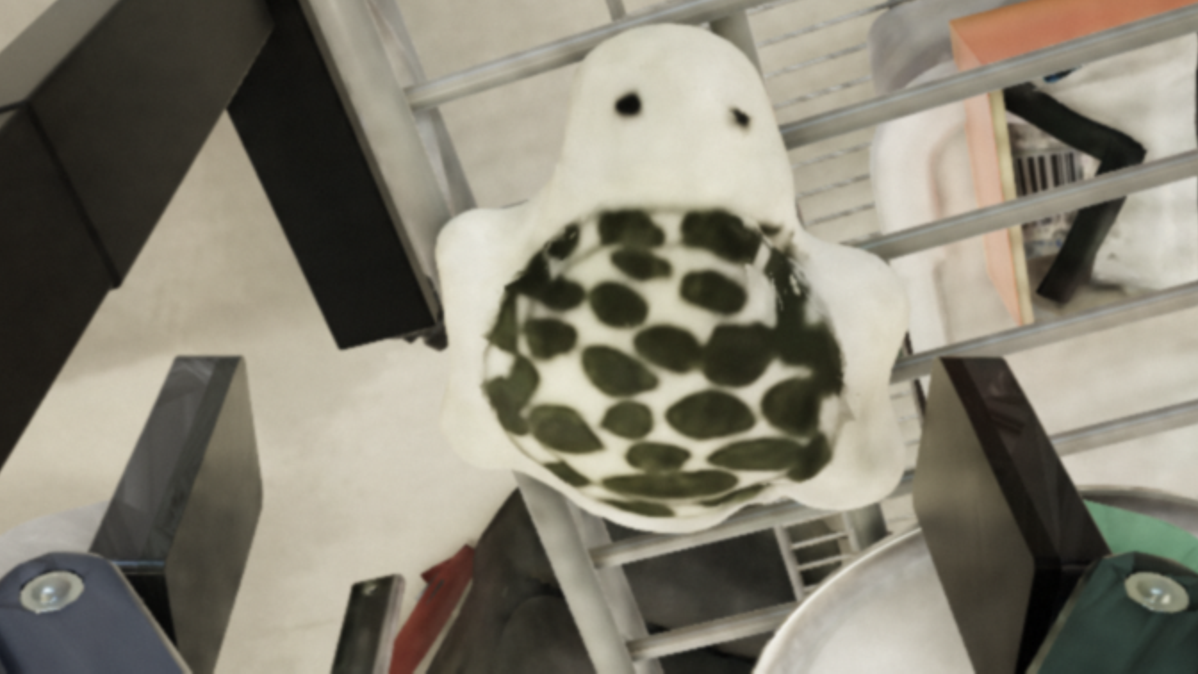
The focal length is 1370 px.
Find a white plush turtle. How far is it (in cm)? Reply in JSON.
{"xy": [771, 386], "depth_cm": 16.2}
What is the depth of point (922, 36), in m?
0.692
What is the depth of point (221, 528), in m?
0.143
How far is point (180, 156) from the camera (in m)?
0.624
